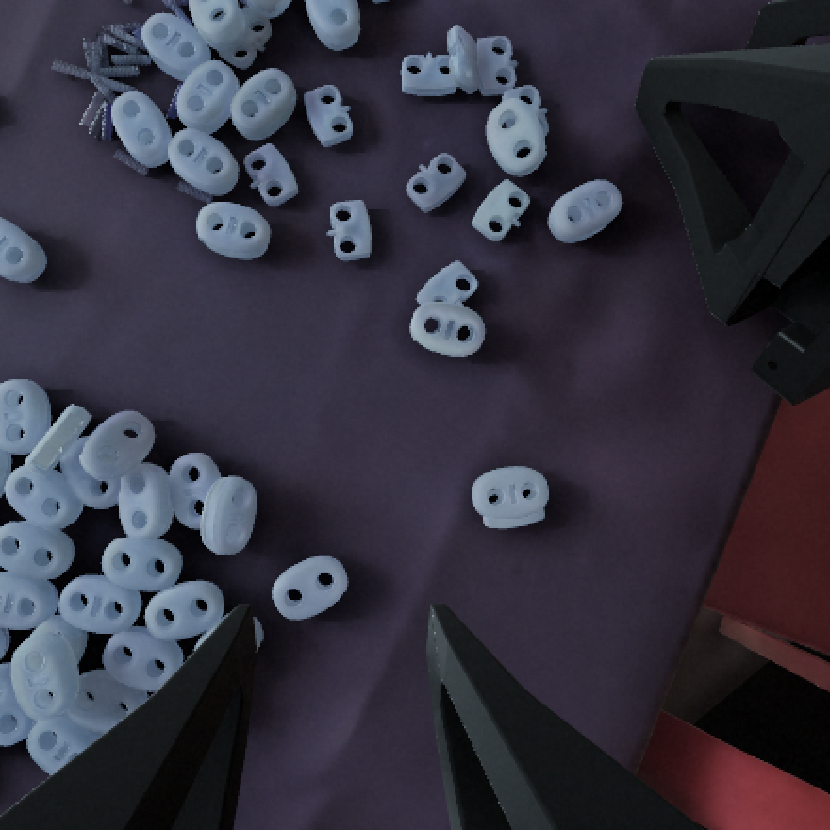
Does the white oval shell at (295, 576) lie closer than 0.1 m to the tips of the claw?
Yep.
how far sideways is the point at (766, 325) from the tool tip
Right: 0.136 m.
How far in the gripper's pointing direction does the point at (766, 325) lie beyond the fingertips?
0.081 m.
